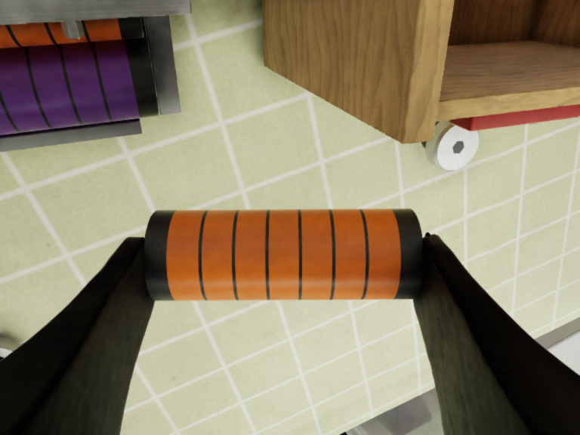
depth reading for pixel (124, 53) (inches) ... 5.8
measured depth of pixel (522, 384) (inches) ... 3.4
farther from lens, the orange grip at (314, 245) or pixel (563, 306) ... pixel (563, 306)
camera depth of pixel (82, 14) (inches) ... 4.8
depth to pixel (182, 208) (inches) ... 9.1
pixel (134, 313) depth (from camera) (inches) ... 5.0
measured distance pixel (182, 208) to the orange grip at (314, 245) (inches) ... 4.7
